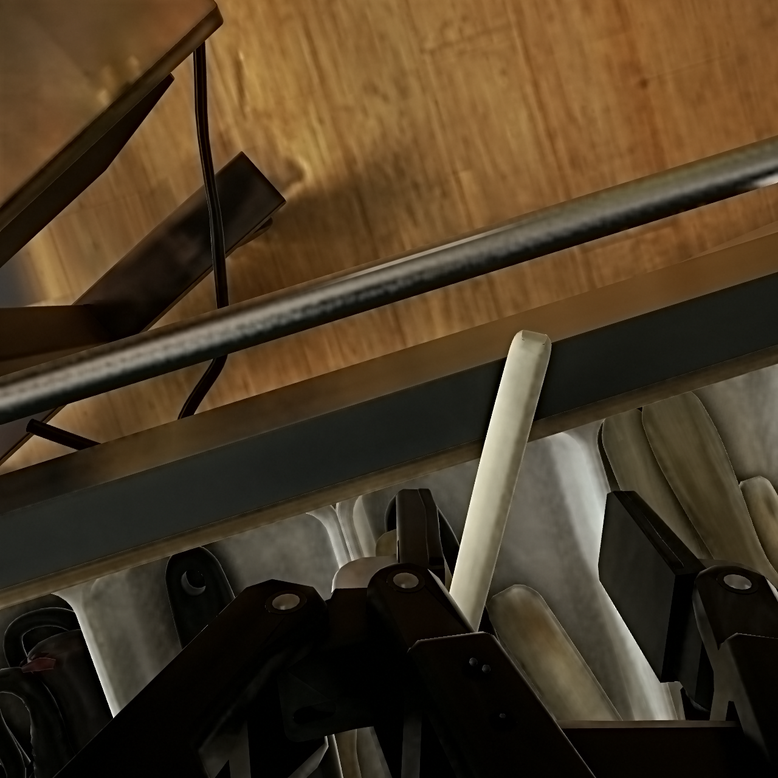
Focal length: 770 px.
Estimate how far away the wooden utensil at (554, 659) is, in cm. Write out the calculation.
Actual size ≈ 2.3 cm
Edge pixels: (528, 678), (575, 646)
Apparent size = √((575 - 528)² + (678 - 646)²) = 57 px
Depth = focal length × actual size / apparent size = 770 × 2.3 / 57 = 31.1 cm
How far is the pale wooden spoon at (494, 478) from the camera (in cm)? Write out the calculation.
Actual size ≈ 1.0 cm
Edge pixels: (477, 474), (515, 484)
Apparent size = √((515 - 477)² + (484 - 474)²) = 39 px
Depth = focal length × actual size / apparent size = 770 × 1.0 / 39 = 19.7 cm
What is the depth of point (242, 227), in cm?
88.2
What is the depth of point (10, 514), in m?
0.199
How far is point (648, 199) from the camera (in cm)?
23.3
